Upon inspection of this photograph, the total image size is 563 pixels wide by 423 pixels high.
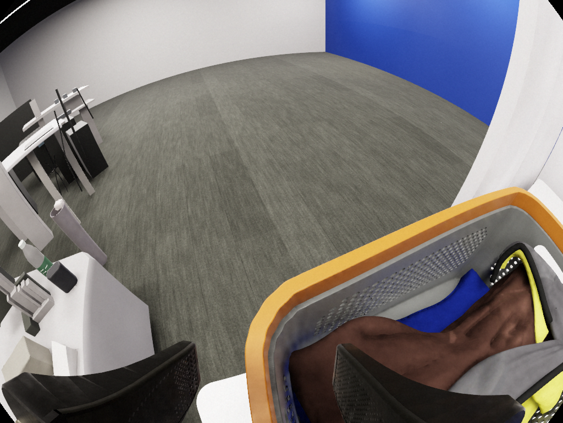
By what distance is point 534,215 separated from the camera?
0.568 feet

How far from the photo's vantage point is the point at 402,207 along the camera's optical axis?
56.36 inches

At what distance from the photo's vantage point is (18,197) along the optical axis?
19.60 inches

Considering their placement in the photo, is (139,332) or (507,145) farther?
(139,332)

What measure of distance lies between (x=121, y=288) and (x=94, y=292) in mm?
205

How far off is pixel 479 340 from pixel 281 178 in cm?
159.4

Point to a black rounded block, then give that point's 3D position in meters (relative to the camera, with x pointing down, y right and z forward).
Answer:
(65, 285), at (0.241, -0.709, 0.510)

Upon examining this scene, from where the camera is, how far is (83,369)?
0.370 meters

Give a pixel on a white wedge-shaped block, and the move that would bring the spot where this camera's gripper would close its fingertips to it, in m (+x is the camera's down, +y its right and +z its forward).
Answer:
(62, 360), offset (0.344, -0.593, 0.260)

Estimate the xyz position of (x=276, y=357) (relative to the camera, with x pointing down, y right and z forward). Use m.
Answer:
(0.096, -0.003, 0.134)

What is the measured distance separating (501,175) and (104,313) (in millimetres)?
1133

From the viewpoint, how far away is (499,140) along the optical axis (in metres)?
0.190

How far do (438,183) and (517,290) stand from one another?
5.730 feet

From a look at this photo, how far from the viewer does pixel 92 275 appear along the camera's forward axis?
60.4 cm

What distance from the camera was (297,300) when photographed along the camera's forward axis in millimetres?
140

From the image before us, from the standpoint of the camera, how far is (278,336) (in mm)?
133

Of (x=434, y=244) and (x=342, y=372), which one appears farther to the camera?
(x=434, y=244)

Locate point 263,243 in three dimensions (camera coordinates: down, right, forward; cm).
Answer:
(18.0, -10.3, 130.1)

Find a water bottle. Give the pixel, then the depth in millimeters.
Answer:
(42, 267), 507 millimeters
